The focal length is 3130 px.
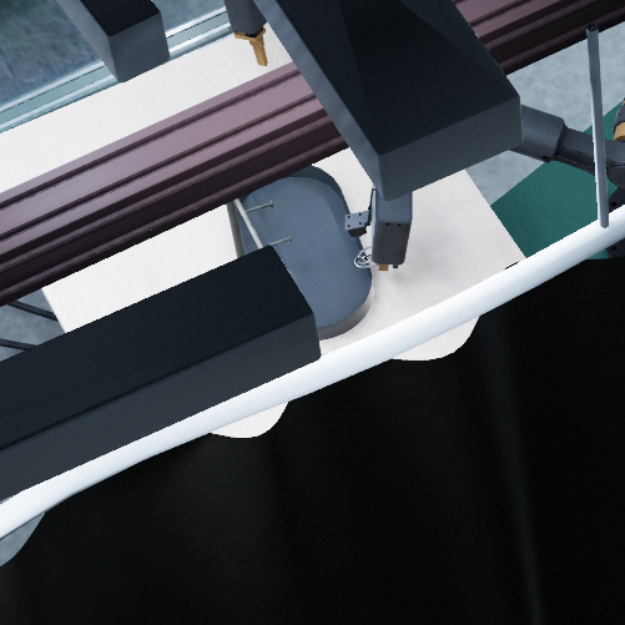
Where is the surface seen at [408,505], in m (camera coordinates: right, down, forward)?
(0.078, 0.157, 2.537)

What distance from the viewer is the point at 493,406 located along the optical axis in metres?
2.44

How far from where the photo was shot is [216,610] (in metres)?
2.51

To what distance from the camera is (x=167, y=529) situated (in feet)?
7.97

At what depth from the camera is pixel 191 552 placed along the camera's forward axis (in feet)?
8.05

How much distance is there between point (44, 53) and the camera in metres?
5.47

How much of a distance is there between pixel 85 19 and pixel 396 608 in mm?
626

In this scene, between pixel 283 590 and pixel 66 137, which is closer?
pixel 283 590

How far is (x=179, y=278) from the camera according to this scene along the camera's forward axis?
14.124 ft

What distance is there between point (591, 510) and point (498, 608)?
11.4cm

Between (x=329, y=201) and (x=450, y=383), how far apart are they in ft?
6.56

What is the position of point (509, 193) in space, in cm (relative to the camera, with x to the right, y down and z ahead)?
(30.4, -18.3, 483.3)

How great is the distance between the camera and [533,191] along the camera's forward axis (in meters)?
4.83

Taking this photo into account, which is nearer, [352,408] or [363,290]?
[352,408]

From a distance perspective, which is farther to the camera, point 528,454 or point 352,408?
point 528,454

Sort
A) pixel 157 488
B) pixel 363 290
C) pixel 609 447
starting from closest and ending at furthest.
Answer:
pixel 157 488, pixel 609 447, pixel 363 290

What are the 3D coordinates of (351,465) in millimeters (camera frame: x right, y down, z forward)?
(31, 121, 2466)

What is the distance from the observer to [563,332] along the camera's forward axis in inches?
96.68

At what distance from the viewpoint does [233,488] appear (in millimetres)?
2368

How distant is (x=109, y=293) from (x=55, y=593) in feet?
6.43

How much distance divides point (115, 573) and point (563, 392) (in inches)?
15.36

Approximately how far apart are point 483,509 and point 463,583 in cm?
13.4

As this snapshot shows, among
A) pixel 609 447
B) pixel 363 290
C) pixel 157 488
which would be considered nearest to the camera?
pixel 157 488
